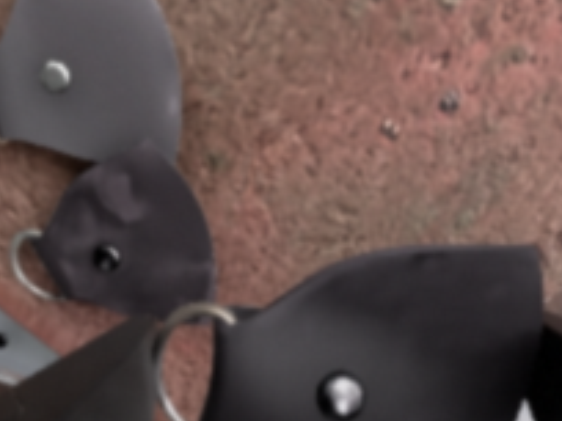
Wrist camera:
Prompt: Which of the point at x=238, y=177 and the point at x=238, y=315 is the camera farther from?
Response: the point at x=238, y=177

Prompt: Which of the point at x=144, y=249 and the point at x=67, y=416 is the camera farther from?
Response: the point at x=144, y=249

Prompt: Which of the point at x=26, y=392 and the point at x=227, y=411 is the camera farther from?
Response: the point at x=227, y=411

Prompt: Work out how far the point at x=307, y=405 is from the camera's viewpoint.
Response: 9.7 centimetres

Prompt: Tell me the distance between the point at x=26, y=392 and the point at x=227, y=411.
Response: 3.4 centimetres

